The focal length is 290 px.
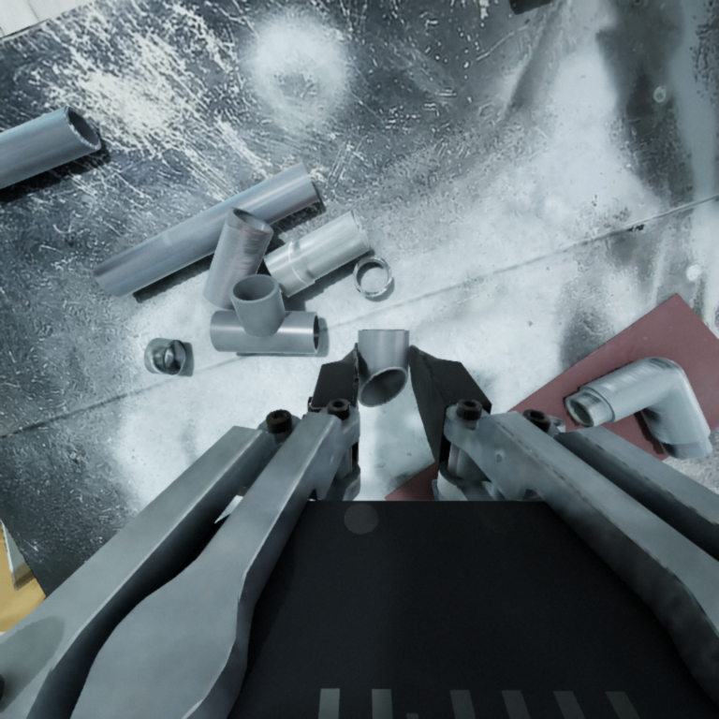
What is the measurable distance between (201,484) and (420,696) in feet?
0.109

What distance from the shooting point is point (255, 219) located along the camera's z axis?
0.554 feet

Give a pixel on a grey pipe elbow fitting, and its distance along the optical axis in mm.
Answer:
(678, 403), 174 mm

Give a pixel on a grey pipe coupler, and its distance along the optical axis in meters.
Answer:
(326, 241), 0.165 meters

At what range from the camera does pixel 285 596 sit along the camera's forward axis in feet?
0.106

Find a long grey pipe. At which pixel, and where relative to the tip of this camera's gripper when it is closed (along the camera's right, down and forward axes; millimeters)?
(159, 256), offset (-131, -57, 39)

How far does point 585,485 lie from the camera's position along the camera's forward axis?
0.039 m

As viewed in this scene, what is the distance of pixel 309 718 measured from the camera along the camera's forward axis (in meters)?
0.024

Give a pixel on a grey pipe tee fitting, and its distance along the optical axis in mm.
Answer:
(254, 307), 152 mm

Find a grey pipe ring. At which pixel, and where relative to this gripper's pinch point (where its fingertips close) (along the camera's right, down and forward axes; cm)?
[174,357], offset (-13.9, 0.3, 6.6)

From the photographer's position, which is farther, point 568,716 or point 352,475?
point 352,475

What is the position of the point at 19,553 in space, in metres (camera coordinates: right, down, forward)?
(-0.371, 0.212, 0.311)

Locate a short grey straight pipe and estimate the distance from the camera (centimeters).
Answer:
(247,242), 15.5 centimeters

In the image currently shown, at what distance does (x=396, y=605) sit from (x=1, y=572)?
24.77 inches

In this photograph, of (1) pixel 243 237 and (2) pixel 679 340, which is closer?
(1) pixel 243 237

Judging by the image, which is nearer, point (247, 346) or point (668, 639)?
point (668, 639)

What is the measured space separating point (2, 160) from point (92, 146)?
0.159ft

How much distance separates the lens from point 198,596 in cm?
2.7

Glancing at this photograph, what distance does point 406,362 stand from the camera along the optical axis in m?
0.121

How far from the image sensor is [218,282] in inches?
6.54

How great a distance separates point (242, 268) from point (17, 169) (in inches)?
5.99

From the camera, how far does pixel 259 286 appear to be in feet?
0.561

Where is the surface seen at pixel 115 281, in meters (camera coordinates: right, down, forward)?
(-0.149, -0.048, 0.174)
